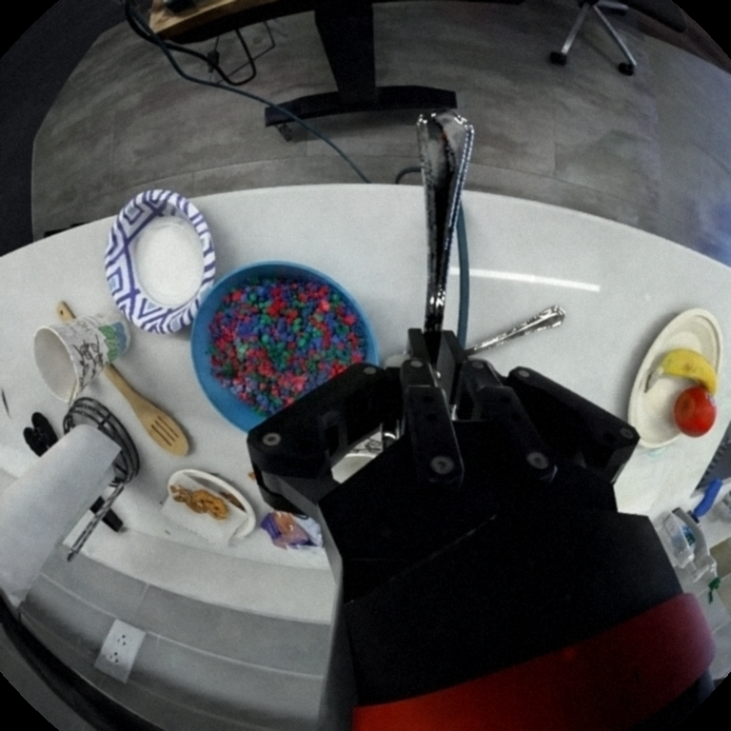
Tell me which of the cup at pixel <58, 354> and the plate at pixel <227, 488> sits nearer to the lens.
The cup sits closer.
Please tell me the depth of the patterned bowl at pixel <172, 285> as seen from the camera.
Close to 317 mm.
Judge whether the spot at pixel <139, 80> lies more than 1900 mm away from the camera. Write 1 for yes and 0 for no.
0
